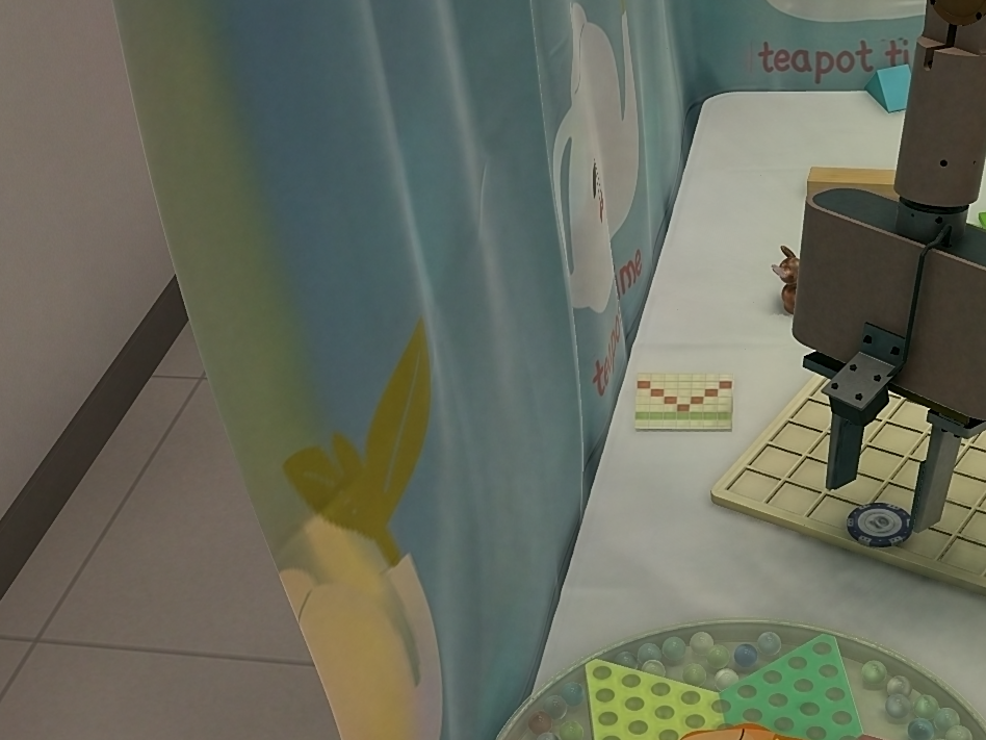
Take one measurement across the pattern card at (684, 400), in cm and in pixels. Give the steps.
Physical size ≈ 6.8 cm
Edges: (635, 400), (732, 400)
Size in the image = 732 - 635 = 97 px
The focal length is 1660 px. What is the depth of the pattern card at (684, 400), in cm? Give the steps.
Distance = focal length × physical size / size in the image = 1660 × 6.8 / 97 = 116.4 cm
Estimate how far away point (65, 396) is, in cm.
240.1
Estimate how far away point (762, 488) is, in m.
1.06
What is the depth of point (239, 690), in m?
2.05
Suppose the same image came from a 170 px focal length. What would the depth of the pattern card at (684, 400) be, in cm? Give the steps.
Distance = focal length × physical size / size in the image = 170 × 6.8 / 97 = 11.9 cm
